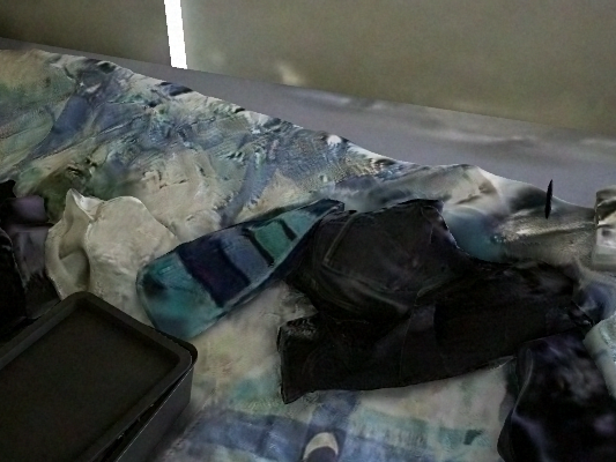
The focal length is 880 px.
> In the actual world, the dark clothing at [358, 302] is how far from the surface at [37, 64], in feet?
approximately 3.2 feet
> If you stretched a string from the surface at [417, 162] straight to the surface at [289, 280], how long would it be, in feet?
approximately 1.5 feet
> What's the depth of the dark clothing at [358, 302] in this frame, in feet?
approximately 4.7 feet
> Find the depth of the surface at [417, 162]. Use feet.
approximately 6.1 feet
> Depth estimate for the surface at [156, 149], please. Use feet.
approximately 5.8 feet
